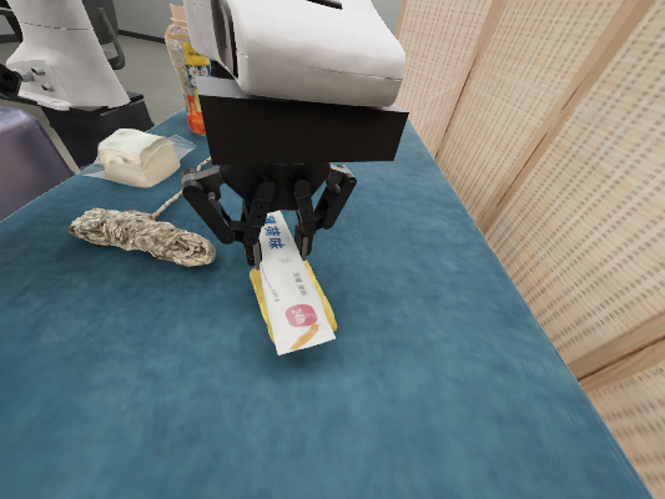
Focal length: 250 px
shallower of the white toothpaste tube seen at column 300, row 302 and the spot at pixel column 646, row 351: The white toothpaste tube seen at column 300, row 302.
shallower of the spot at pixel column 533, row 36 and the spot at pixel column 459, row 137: The spot at pixel column 533, row 36.
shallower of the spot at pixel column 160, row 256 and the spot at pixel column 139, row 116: The spot at pixel column 160, row 256.
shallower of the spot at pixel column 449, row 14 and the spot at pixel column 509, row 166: The spot at pixel column 509, row 166.
